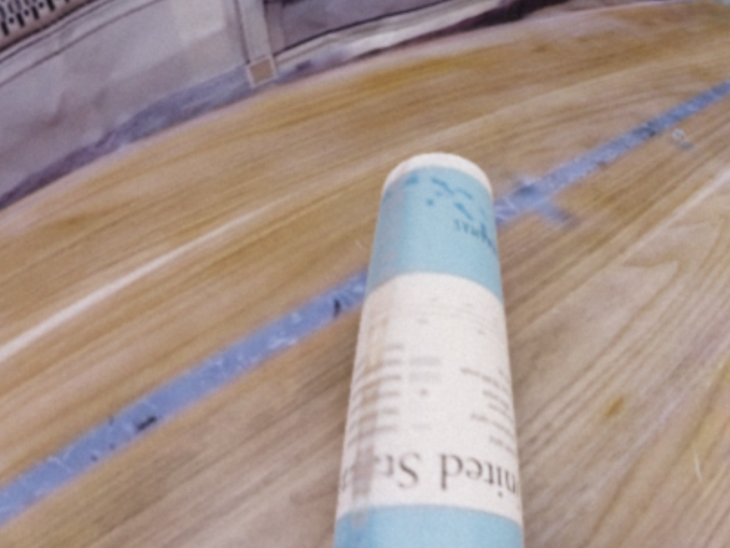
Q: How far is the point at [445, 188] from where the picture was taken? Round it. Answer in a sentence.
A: The depth of the point at [445, 188] is 0.24m.
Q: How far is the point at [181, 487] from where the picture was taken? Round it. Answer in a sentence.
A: The depth of the point at [181, 487] is 0.21m.
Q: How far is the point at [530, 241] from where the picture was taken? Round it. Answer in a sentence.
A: The depth of the point at [530, 241] is 0.30m.
